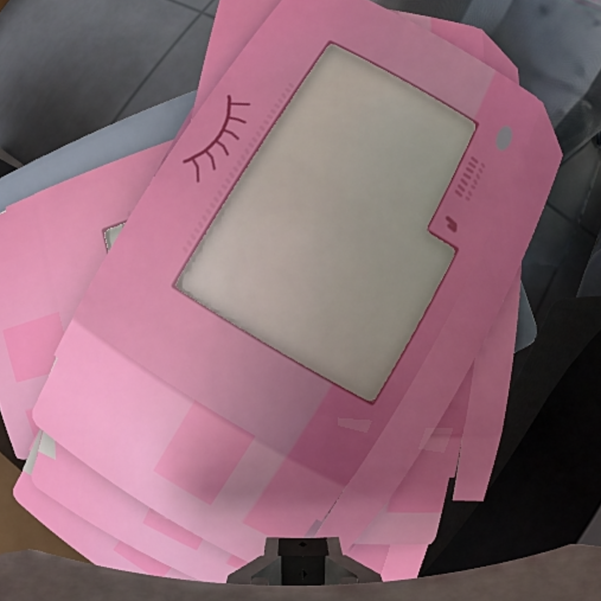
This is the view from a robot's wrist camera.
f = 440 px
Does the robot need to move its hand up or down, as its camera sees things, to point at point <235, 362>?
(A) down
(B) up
B

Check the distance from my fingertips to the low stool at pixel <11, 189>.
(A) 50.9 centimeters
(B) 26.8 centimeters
B

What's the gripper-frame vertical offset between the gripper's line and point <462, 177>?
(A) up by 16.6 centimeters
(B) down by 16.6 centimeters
A

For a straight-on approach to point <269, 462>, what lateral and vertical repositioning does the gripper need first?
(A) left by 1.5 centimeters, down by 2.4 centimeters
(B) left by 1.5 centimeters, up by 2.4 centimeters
B

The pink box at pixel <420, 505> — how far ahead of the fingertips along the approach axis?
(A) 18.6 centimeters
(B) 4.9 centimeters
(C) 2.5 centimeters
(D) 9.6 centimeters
B

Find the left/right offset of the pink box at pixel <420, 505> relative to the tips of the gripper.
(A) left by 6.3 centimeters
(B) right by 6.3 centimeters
B

